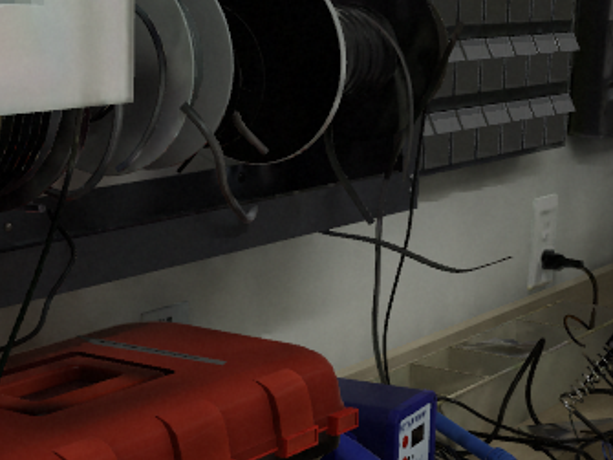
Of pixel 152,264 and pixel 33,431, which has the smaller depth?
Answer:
pixel 33,431
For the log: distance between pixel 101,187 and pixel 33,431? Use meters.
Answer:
0.40
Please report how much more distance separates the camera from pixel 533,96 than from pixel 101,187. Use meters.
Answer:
0.63
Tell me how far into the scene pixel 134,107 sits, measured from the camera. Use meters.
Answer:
1.29
